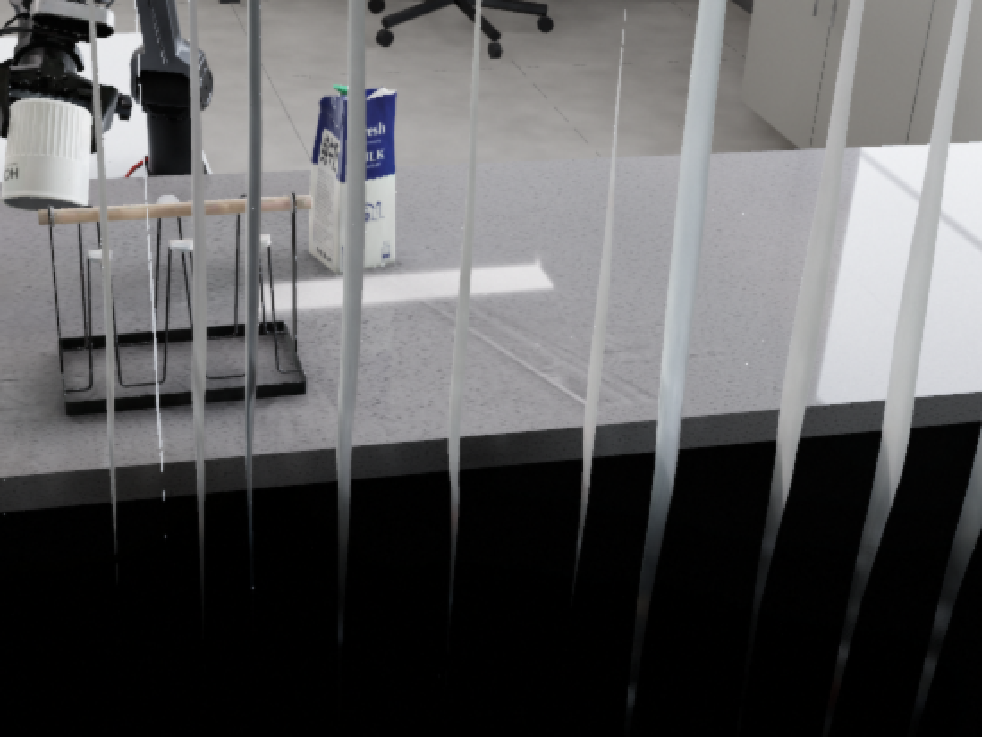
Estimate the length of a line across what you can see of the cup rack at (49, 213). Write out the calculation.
Actual size: about 18.7 cm
Edge pixels: (68, 209), (78, 414)
Size in pixels = sqrt((78 - 68)^2 + (414 - 209)^2) = 205 px
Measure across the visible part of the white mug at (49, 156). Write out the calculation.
Actual size: about 7.7 cm
Edge pixels: (5, 152), (89, 160)
Size in pixels = sqrt((89 - 5)^2 + (160 - 152)^2) = 84 px
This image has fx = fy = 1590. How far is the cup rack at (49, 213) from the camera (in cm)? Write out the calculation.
Depth = focal length * actual size / size in pixels = 1590 * 18.7 / 205 = 145.0 cm
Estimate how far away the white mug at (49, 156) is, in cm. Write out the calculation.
Depth = focal length * actual size / size in pixels = 1590 * 7.7 / 84 = 145.8 cm
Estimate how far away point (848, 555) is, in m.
1.742
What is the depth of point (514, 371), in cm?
158.7
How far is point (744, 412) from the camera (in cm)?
154.6
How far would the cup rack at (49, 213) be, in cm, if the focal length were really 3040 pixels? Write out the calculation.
Depth = focal length * actual size / size in pixels = 3040 * 18.7 / 205 = 277.3 cm
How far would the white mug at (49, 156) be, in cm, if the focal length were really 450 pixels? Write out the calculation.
Depth = focal length * actual size / size in pixels = 450 * 7.7 / 84 = 41.2 cm
